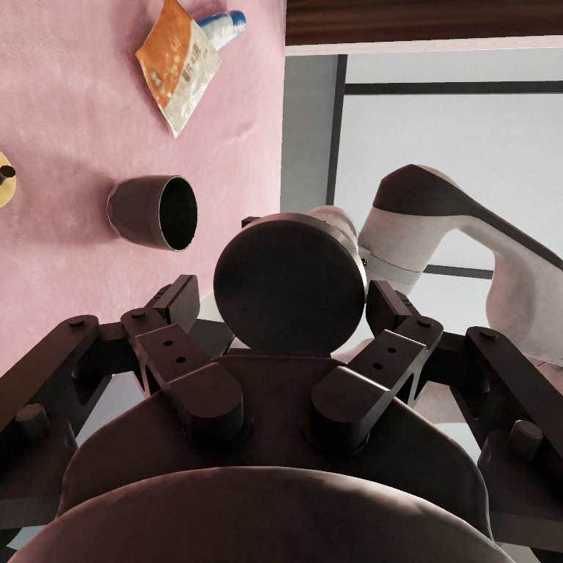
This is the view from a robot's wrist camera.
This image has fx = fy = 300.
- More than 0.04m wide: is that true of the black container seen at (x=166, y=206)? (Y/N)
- Y.
